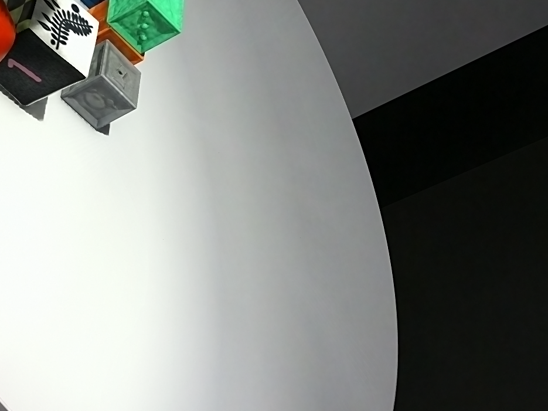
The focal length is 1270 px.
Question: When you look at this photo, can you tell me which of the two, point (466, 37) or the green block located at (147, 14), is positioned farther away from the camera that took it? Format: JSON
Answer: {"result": "point (466, 37)"}

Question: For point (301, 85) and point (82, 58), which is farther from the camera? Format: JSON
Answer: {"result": "point (301, 85)"}

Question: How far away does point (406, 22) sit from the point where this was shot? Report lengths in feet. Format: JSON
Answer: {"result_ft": 7}

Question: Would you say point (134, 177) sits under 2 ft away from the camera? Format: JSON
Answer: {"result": false}

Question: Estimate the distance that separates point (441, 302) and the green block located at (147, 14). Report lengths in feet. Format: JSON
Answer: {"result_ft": 3}

